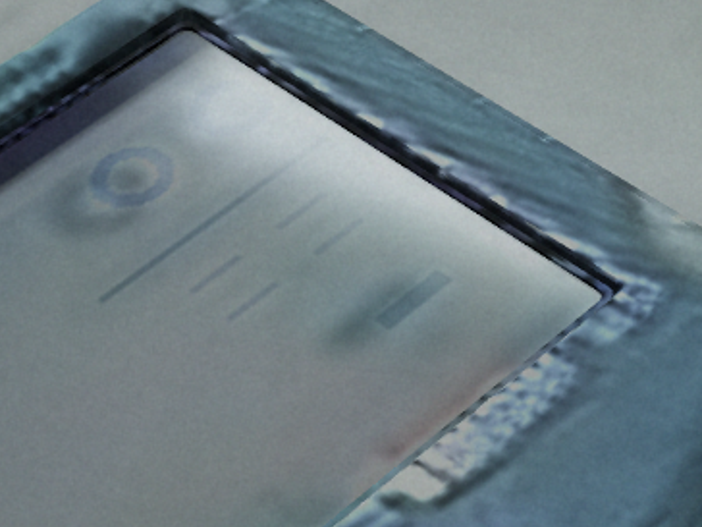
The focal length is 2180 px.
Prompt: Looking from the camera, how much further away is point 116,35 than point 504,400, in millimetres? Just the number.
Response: 101

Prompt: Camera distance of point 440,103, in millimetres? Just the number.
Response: 534

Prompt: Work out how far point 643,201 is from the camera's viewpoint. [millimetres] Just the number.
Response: 503

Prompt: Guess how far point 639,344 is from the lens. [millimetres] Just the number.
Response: 473

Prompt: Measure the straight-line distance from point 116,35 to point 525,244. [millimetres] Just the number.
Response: 132

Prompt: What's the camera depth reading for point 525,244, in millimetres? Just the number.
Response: 503

